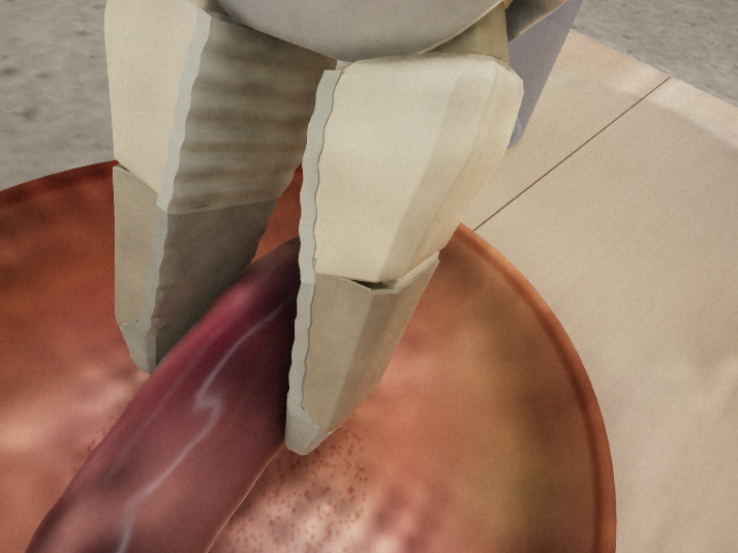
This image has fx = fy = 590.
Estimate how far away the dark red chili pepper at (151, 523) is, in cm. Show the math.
Physical size ~ 3.3 cm
Opposite edges: (67, 483), (208, 550)
Apparent size = sqrt((208 - 67)**2 + (550 - 483)**2) = 156 px
Distance = focal length * physical size / apparent size = 590 * 3.3 / 156 = 12.5 cm
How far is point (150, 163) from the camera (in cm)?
12.8
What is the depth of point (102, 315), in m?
0.203
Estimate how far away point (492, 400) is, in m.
0.195
